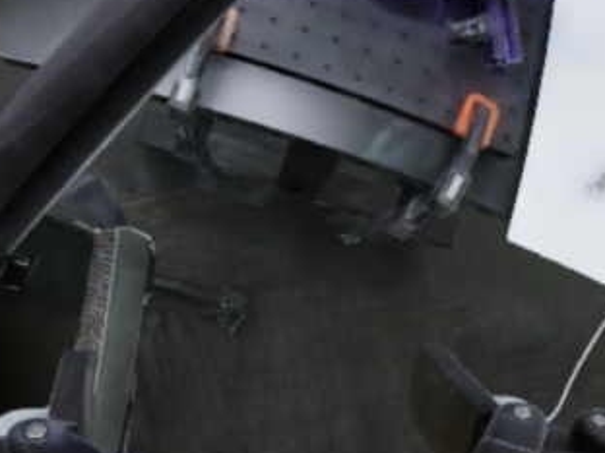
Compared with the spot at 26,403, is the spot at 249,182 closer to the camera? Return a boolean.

false

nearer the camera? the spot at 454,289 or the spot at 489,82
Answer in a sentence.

For the spot at 454,289 versus the spot at 489,82, closer to the camera is the spot at 489,82.

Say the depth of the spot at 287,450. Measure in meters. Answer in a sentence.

The distance from the camera to the spot at 287,450 comes out to 1.162 meters.

